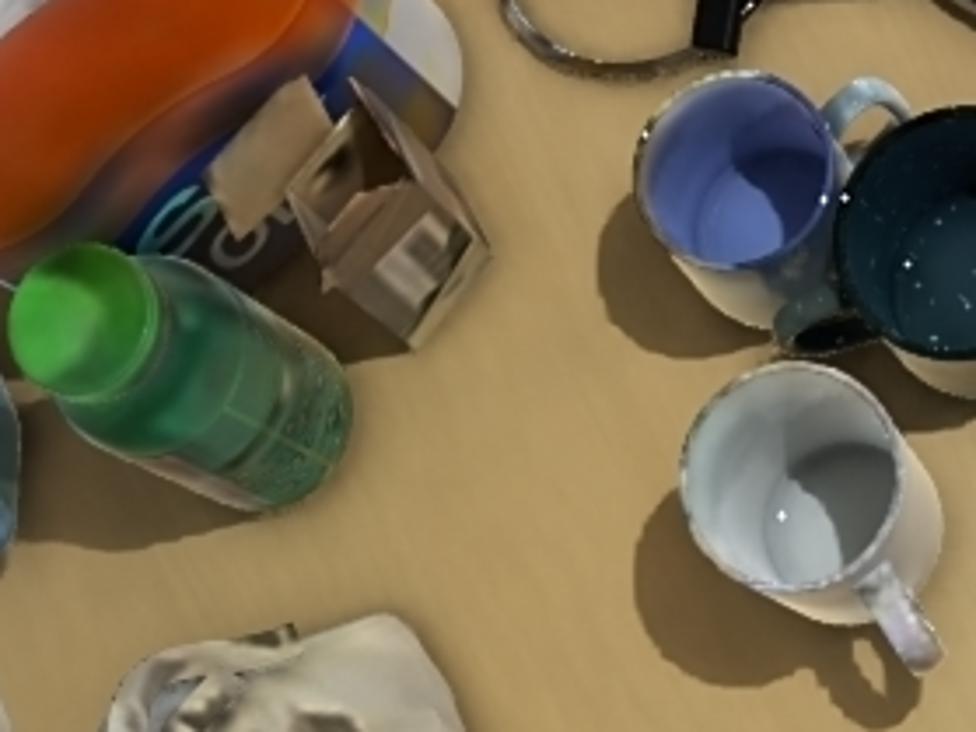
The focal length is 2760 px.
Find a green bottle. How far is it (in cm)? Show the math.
Pixel: (211, 380)
Opposite edges: (167, 479), (263, 308)
Size in the image = sqrt((263 - 167)^2 + (479 - 308)^2) = 196 px
Actual size: about 8.2 cm
Distance = focal length * actual size / size in the image = 2760 * 8.2 / 196 = 115.5 cm
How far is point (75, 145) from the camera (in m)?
1.084
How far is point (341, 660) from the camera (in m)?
1.191
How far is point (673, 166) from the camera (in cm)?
116.5
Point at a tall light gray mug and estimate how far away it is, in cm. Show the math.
Pixel: (806, 492)
Opposite edges: (784, 605), (885, 413)
Size in the image = sqrt((885 - 784)^2 + (605 - 413)^2) = 217 px
Actual size: about 8.7 cm
Distance = focal length * actual size / size in the image = 2760 * 8.7 / 217 = 110.7 cm
